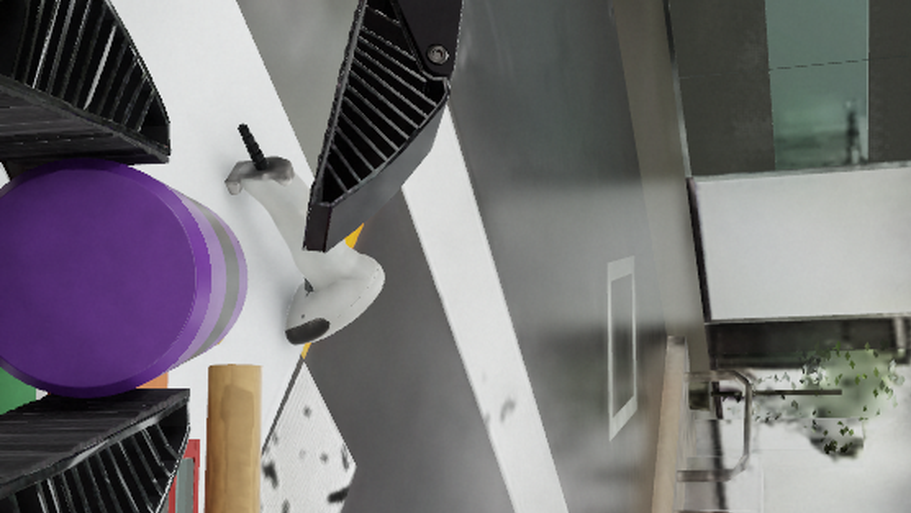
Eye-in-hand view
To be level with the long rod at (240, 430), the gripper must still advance 0.17m.
